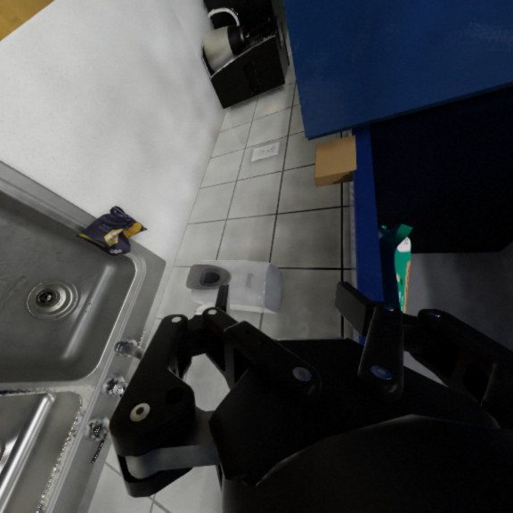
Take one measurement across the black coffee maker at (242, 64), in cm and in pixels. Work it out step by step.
Actual size ≈ 40.8 cm
Edge pixels: (209, 77), (286, 48)
Apparent size = √((286 - 209)² + (77 - 48)²) = 82 px
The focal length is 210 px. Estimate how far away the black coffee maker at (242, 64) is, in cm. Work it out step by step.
Depth = focal length · actual size / apparent size = 210 · 40.8 / 82 = 104.5 cm
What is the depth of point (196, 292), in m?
0.597
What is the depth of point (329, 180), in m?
0.266
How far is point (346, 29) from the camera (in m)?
0.187
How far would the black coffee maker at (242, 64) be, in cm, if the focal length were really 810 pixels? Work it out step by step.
Depth = focal length · actual size / apparent size = 810 · 40.8 / 82 = 403.0 cm
